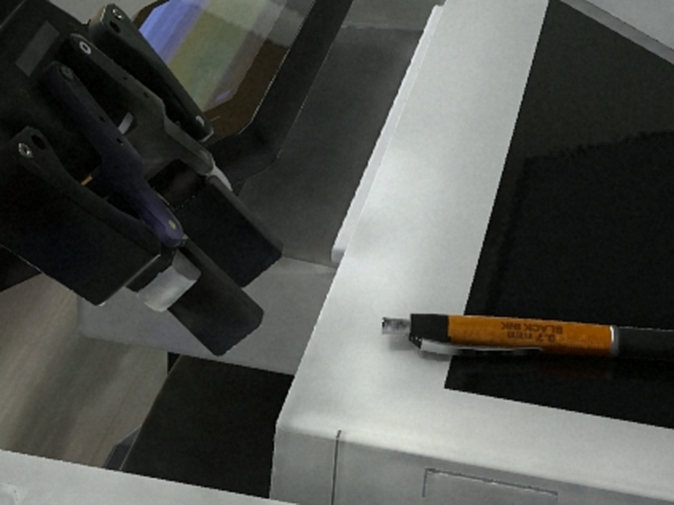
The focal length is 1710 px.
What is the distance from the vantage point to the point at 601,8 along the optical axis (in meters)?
0.49

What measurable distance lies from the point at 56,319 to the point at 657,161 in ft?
5.59

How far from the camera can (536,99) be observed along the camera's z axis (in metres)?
0.81

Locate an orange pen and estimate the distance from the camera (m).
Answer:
[630,348], 0.631 m

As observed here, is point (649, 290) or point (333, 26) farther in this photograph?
point (333, 26)

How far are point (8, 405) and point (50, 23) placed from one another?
1700 millimetres

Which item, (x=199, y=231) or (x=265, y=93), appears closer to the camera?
(x=199, y=231)

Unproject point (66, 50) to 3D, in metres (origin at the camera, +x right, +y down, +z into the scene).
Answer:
(-0.088, -0.066, 0.555)

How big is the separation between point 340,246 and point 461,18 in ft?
0.69

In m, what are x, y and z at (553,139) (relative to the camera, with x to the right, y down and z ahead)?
(0.098, -0.051, 0.776)

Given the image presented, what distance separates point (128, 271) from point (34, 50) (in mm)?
82

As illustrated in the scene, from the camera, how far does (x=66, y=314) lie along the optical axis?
7.838 ft

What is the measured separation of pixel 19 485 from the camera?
1.909ft

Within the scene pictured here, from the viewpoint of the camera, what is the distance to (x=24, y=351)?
2.31m

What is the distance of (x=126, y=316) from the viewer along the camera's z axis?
30.05 inches

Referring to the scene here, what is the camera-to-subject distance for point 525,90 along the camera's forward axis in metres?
0.82

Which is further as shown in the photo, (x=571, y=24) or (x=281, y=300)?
(x=571, y=24)

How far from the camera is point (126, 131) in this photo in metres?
0.58
